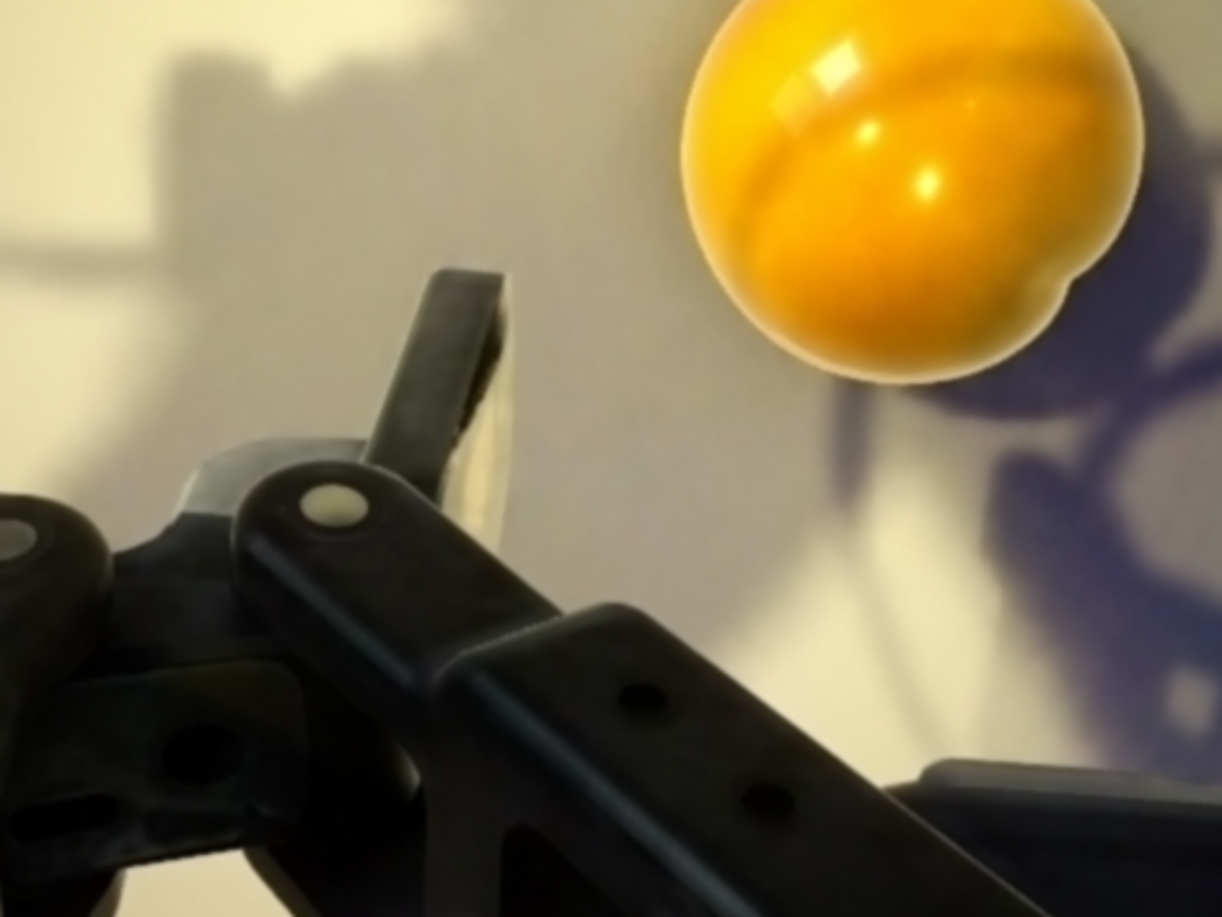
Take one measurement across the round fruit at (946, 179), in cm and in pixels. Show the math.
Actual span: about 5.5 cm
Opposite edges: (732, 11), (1073, 279)
Apparent span = sqrt((1073 - 732)^2 + (279 - 11)^2) = 434 px
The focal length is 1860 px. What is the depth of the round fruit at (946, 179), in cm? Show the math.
Depth = focal length * actual span / apparent span = 1860 * 5.5 / 434 = 23.6 cm
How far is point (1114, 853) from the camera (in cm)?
9.2
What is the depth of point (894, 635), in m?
0.310
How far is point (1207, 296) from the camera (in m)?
0.284
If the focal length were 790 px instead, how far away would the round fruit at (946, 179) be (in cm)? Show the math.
Depth = focal length * actual span / apparent span = 790 * 5.5 / 434 = 10.0 cm
